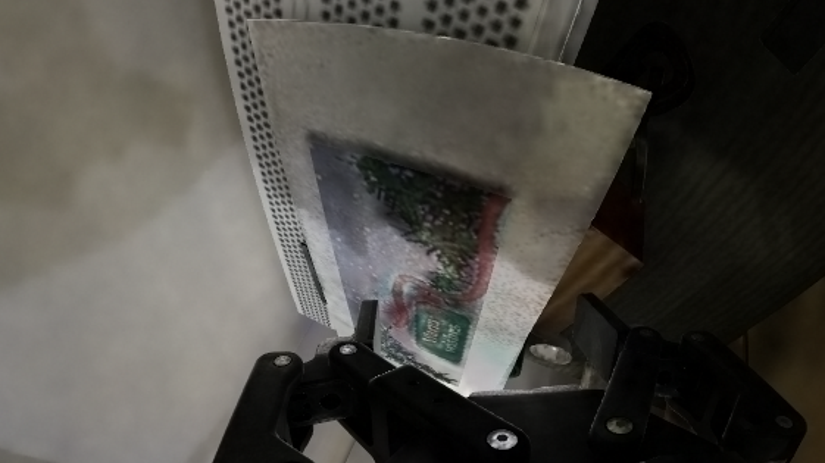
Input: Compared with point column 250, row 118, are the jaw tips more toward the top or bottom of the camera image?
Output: Bottom
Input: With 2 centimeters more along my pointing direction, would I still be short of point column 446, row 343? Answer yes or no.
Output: Yes
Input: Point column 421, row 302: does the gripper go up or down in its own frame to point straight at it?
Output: Down
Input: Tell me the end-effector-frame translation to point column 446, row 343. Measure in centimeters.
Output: 0.7 centimeters left, 4.5 centimeters down, 5.2 centimeters forward
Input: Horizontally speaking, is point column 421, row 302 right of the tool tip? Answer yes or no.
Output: No
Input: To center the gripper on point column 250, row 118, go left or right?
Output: Left
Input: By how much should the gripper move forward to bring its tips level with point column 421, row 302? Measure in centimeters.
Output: Approx. 3.4 centimeters
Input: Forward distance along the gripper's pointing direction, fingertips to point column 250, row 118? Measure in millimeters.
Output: Approx. 6 millimeters
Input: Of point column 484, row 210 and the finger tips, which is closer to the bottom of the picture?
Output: The finger tips
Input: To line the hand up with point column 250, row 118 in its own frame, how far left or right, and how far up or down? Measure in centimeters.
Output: 9.3 centimeters left, 8.2 centimeters up
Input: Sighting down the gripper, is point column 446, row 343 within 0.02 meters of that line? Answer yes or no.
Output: No
